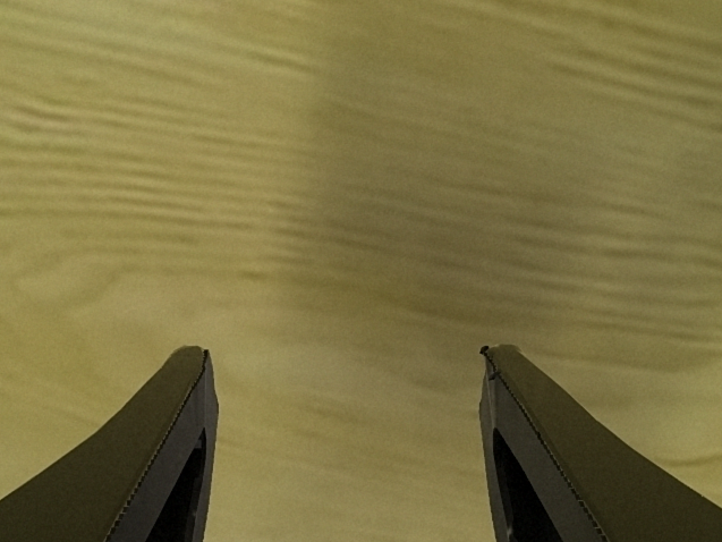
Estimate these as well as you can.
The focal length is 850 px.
**Which object has the greater depth, the spot at pixel x=500, y=268 or the spot at pixel x=3, y=22? Use a full sentence.**
As for the spot at pixel x=500, y=268 and the spot at pixel x=3, y=22, the farther away is the spot at pixel x=500, y=268.

**Which object has the greater depth, the spot at pixel x=154, y=394 or the spot at pixel x=656, y=72? Use a full sentence.**
As for the spot at pixel x=154, y=394 and the spot at pixel x=656, y=72, the farther away is the spot at pixel x=656, y=72.

**Which object has the greater depth, the spot at pixel x=425, y=9 or the spot at pixel x=32, y=244? Use a full sentence.**
As for the spot at pixel x=425, y=9 and the spot at pixel x=32, y=244, the farther away is the spot at pixel x=32, y=244.

**Work out how far the spot at pixel x=322, y=155 is from the camera's viewpoint. Use a full sentence.**
Relative to the camera, the spot at pixel x=322, y=155 sits at a depth of 248 mm.

**Please estimate how far the spot at pixel x=656, y=72 lies from the spot at pixel x=3, y=22. Use a full sentence.**
The distance separating the spot at pixel x=656, y=72 and the spot at pixel x=3, y=22 is roughly 177 mm.

**Please give distance of the spot at pixel x=32, y=244 from the spot at pixel x=154, y=394. Use a full sentence.**
Going straight from the spot at pixel x=32, y=244 to the spot at pixel x=154, y=394 covers 170 mm.

